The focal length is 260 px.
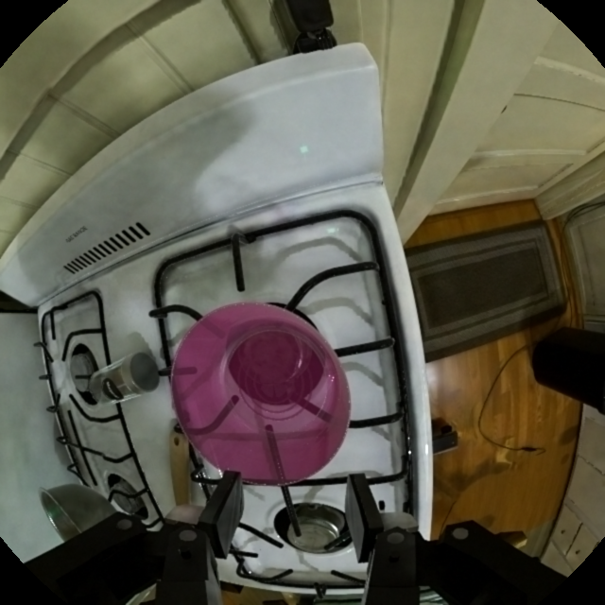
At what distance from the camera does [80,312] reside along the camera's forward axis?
12.33 inches

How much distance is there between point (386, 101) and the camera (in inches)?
8.39

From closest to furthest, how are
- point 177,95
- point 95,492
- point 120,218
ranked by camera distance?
point 177,95
point 120,218
point 95,492

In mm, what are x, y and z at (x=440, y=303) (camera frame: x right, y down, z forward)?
(592, 6, 1029)

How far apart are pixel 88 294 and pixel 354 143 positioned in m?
0.366

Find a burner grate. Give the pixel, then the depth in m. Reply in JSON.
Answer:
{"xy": [136, 461], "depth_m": 0.259}

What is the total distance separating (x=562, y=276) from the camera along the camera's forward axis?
2.910 feet

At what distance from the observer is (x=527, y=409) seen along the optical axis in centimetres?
92.4

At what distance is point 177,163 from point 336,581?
50.6 centimetres

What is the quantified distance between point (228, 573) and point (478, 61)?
2.224 feet

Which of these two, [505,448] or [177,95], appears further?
[505,448]

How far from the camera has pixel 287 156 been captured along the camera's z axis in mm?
175

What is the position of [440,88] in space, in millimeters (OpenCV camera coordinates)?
(146, -227, 187)

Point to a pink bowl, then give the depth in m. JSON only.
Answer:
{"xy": [227, 341], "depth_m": 0.197}

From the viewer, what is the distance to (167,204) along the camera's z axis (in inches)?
7.75

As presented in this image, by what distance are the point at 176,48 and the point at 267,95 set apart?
8.5cm

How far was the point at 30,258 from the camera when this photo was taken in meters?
0.206

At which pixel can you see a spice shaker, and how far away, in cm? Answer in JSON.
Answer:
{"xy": [106, 392], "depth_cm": 21.6}

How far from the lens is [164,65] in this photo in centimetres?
11.9

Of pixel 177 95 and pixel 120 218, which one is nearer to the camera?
pixel 177 95
